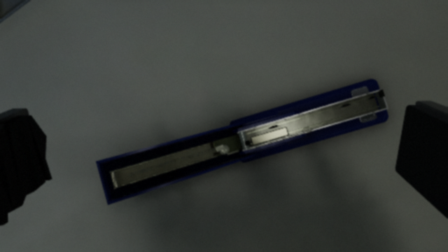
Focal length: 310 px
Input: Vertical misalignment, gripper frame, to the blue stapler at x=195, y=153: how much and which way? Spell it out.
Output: Sixty-one millimetres down
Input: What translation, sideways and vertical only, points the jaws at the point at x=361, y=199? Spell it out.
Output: One hundred ten millimetres to the right / one hundred six millimetres down
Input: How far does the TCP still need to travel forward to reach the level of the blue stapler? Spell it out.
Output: One hundred twenty-six millimetres
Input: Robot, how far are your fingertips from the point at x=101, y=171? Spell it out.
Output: One hundred fifty-six millimetres
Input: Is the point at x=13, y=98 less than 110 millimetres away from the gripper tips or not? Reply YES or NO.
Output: NO
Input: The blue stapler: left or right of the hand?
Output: Left
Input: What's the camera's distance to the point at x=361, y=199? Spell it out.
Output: Two hundred forty-eight millimetres
